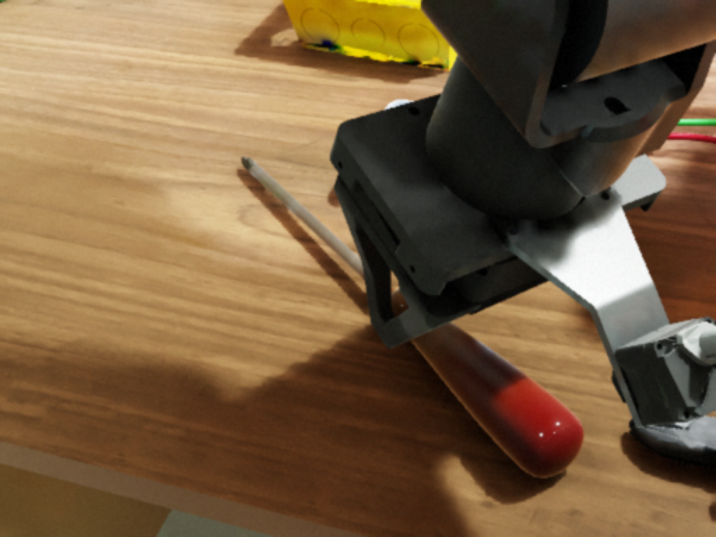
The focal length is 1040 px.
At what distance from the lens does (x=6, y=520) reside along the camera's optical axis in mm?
1058

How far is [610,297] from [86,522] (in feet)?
3.299

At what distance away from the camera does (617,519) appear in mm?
376

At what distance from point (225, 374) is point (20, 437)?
0.292 feet

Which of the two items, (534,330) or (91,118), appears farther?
(91,118)

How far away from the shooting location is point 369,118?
1.133 feet

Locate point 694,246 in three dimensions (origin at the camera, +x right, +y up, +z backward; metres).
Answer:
(0.153, 0.010, -0.475)

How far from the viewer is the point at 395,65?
0.615m

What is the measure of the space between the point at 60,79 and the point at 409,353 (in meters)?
0.325

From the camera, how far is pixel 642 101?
304 mm

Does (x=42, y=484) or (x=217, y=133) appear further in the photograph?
(x=42, y=484)

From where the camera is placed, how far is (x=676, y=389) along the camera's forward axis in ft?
0.977

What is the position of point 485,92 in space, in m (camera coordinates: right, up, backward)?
(0.037, 0.051, -0.303)

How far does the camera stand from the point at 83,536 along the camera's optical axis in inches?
47.27

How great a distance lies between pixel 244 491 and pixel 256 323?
0.091 m

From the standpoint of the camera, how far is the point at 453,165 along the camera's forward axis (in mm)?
328

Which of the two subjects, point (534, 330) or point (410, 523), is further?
point (534, 330)

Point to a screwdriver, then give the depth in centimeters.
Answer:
(485, 374), 39.9 centimeters
